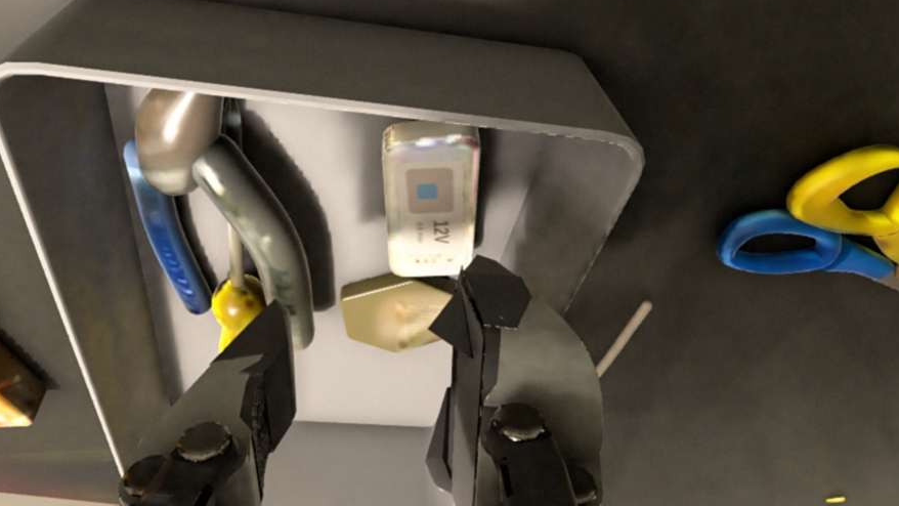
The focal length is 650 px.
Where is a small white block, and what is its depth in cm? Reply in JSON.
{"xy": [433, 239], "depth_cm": 18.8}
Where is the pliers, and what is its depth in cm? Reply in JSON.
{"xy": [180, 162], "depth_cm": 15.4}
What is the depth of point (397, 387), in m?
0.271
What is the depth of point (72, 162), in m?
0.152
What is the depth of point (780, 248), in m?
0.219
